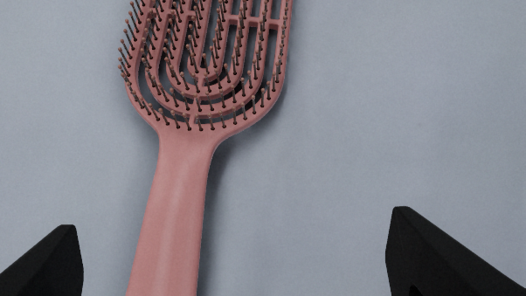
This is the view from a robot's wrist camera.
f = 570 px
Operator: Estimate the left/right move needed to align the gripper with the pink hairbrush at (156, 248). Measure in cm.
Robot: left by 2.8
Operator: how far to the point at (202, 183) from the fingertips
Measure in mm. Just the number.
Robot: 105
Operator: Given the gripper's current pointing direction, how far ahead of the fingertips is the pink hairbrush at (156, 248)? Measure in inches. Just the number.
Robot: 2.7
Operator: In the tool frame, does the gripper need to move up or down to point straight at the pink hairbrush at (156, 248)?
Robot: down
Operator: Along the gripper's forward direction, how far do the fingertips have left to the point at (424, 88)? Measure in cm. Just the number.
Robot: 13.4
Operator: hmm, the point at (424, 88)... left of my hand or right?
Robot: right
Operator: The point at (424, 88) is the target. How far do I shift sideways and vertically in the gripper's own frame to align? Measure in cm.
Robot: right by 8.5 and down by 4.2
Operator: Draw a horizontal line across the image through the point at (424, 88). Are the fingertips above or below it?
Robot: below
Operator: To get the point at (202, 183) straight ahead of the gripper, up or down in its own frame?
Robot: down
